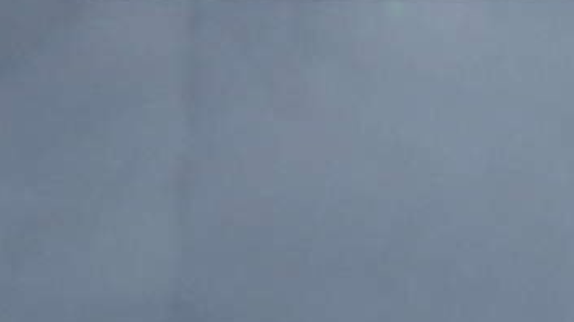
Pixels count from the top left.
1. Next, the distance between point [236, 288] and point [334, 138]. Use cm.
2.6 centimetres.
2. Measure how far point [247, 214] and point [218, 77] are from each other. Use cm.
2.1 centimetres.
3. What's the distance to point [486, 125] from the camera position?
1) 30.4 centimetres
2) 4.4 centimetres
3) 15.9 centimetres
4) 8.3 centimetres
3)
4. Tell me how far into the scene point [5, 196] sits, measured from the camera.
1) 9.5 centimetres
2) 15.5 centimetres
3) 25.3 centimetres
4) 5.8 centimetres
2)
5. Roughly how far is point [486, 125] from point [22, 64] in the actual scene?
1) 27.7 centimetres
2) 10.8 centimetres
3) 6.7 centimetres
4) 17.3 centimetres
3)
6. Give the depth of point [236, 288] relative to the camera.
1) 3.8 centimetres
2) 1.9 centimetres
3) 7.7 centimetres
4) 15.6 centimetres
4)
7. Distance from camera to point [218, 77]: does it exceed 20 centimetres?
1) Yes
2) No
2)
